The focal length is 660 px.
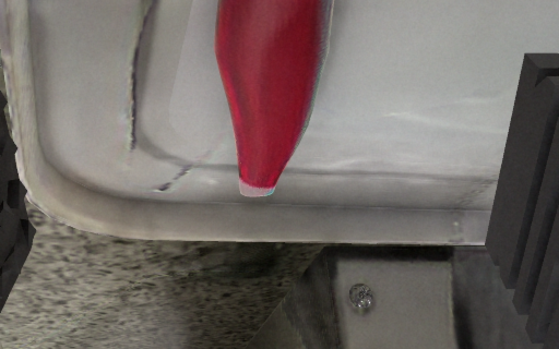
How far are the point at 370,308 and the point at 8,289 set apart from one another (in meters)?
0.18

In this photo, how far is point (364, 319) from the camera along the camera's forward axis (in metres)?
0.24

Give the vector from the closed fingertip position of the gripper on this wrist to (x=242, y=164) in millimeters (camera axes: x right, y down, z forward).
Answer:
(-9, -1, 110)

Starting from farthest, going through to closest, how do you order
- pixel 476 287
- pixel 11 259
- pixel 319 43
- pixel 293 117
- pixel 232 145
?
pixel 476 287 > pixel 232 145 > pixel 293 117 > pixel 319 43 > pixel 11 259

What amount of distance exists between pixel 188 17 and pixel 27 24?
0.03 m

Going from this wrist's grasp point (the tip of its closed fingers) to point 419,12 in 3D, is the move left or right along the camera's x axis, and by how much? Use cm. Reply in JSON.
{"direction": "right", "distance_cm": 3.4}

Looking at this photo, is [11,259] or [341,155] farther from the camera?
[341,155]

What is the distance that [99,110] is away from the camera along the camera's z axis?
17.6 centimetres

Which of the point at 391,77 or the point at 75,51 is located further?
the point at 391,77

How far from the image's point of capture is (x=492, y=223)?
76 millimetres

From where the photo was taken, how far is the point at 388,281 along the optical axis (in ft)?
0.80

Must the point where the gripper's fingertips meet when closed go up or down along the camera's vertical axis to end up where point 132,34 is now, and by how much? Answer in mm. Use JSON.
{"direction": "up", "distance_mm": 30}

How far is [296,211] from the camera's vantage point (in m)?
0.24

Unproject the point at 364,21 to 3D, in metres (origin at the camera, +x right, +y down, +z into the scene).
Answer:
(0.020, -0.036, 0.155)

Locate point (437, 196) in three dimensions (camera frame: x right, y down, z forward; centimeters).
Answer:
(5.8, 0.8, 24.5)

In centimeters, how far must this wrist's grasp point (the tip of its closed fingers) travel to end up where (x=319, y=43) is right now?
7.4

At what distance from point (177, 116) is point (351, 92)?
4.8 centimetres

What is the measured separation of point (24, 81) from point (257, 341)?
8.73 inches

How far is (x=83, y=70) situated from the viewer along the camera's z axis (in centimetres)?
16.1

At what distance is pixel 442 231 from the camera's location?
25.3 centimetres

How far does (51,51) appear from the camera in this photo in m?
0.15

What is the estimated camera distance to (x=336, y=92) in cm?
18.0

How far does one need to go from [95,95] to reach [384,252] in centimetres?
12.9

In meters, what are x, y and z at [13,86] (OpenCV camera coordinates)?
(-0.057, -0.019, 0.143)

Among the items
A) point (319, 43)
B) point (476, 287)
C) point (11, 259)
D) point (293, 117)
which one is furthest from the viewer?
point (476, 287)

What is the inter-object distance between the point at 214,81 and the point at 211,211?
71 mm
